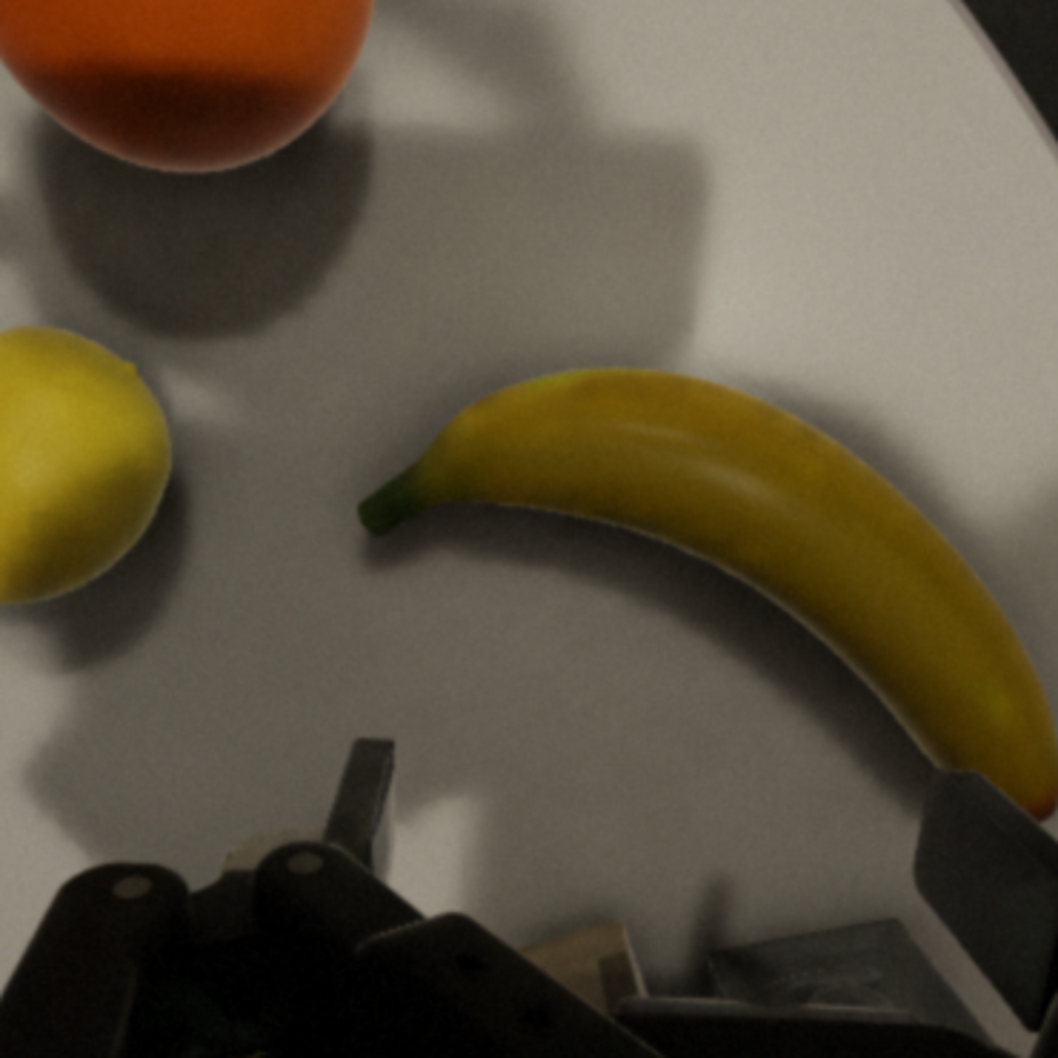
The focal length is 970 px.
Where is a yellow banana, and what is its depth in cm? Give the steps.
Position in the image: (824, 498)
Edge pixels: (452, 417), (1034, 668)
Apparent span = √((1034 − 452)² + (668 − 417)²) = 634 px
Actual span ≈ 14.1 cm
Depth = focal length × actual span / apparent span = 970 × 14.1 / 634 = 21.6 cm
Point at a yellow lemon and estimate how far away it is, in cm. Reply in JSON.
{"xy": [18, 444], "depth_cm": 18.3}
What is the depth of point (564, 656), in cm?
24.9
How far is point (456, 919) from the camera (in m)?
0.095
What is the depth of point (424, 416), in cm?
23.2
